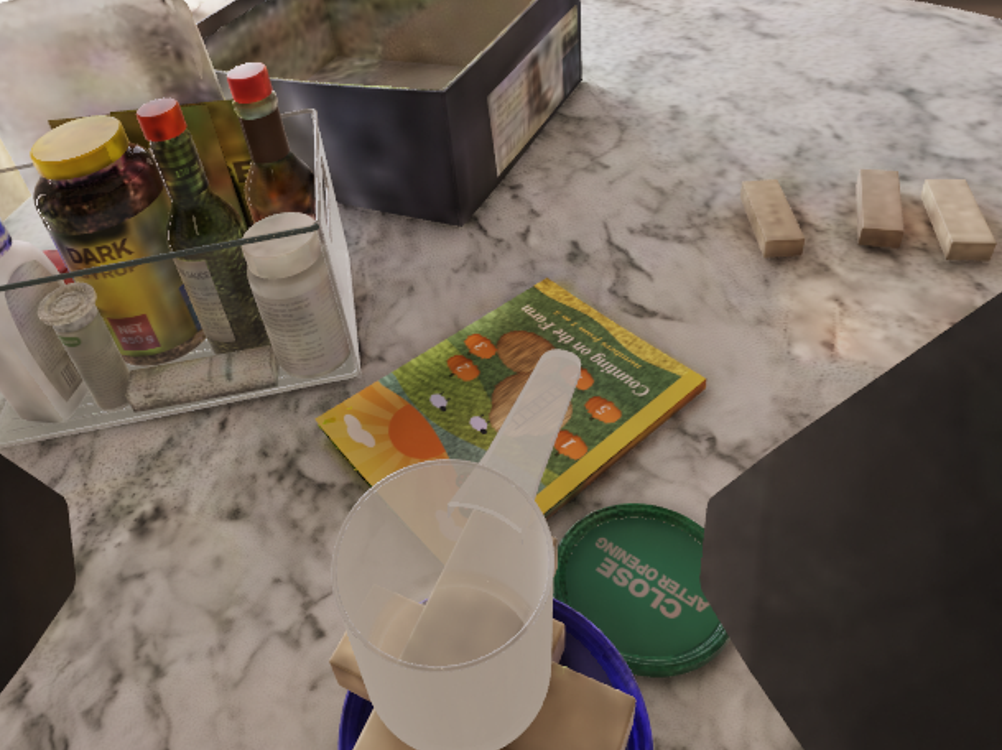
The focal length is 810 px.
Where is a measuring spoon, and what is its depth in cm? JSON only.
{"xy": [451, 676], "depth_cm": 14.7}
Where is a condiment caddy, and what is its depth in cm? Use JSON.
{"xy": [5, 344], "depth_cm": 47.2}
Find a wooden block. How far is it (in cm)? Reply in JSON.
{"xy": [881, 191], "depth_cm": 57.0}
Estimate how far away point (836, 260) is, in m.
0.545
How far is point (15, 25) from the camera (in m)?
0.507
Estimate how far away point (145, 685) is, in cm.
39.0
